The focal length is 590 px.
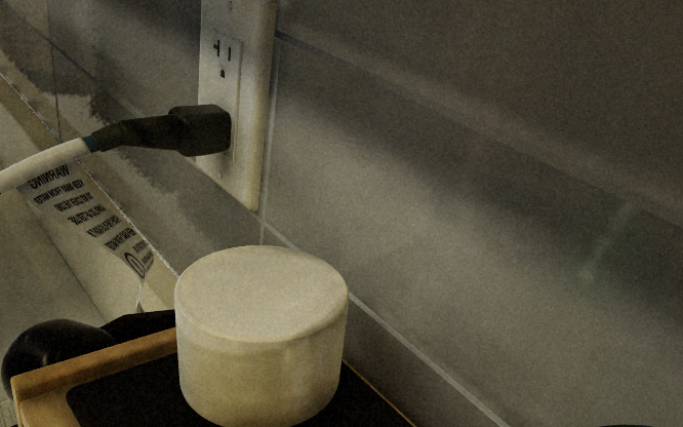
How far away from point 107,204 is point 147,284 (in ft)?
0.448

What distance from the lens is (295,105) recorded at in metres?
0.299

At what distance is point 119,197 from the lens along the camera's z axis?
54.3cm

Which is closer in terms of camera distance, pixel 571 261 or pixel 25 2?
pixel 571 261

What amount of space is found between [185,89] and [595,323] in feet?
0.995

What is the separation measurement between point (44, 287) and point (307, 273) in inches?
17.98

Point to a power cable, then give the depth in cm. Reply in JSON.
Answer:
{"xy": [2, 183], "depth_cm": 28.4}

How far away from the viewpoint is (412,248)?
9.72 inches

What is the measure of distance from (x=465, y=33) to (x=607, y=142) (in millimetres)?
66

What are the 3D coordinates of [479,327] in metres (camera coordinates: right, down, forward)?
(0.054, 0.045, 0.223)

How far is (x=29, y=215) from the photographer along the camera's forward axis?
0.711 metres

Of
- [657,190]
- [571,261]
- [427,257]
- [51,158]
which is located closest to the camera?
[657,190]

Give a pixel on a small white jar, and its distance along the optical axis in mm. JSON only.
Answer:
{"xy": [271, 325], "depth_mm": 195}

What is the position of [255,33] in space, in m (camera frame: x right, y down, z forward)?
(-0.042, -0.088, 0.305)

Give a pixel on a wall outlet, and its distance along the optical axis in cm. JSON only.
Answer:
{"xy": [238, 89], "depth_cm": 32.6}

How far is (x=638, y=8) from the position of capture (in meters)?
0.160

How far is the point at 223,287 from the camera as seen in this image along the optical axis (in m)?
0.212

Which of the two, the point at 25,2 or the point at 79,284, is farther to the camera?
the point at 25,2

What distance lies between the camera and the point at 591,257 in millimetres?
181

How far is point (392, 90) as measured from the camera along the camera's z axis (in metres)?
0.242
